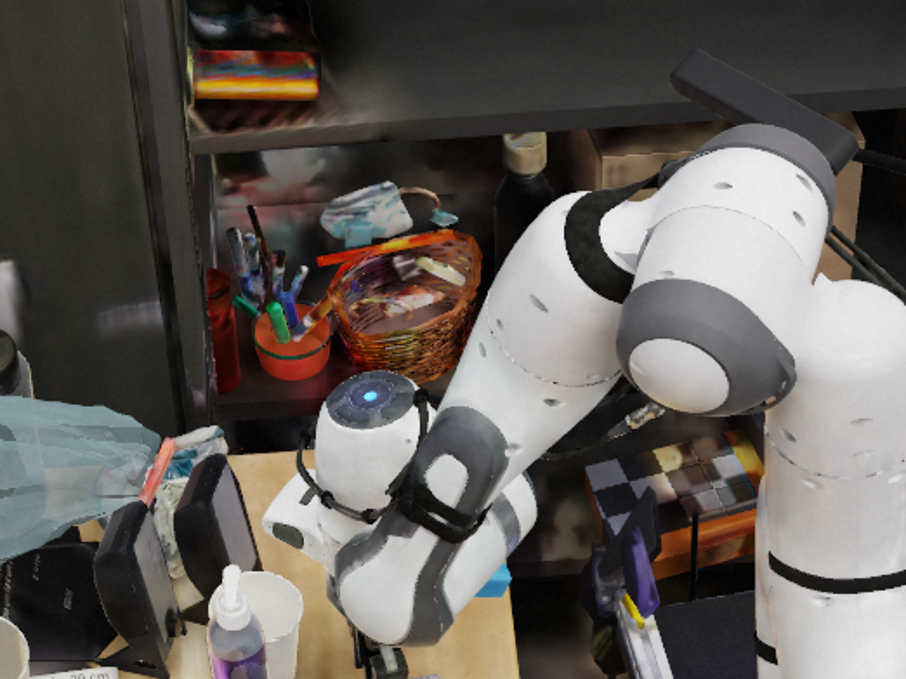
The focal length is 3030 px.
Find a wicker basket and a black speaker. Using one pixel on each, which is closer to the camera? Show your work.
Wicker basket: pixel (384, 316), depth ≈ 318.4 cm
Black speaker: pixel (151, 634), depth ≈ 254.7 cm
Comparison: 254.7 < 318.4
Closer: black speaker
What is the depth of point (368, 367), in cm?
308.0
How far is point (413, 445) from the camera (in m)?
2.290
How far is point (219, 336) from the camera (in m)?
3.062
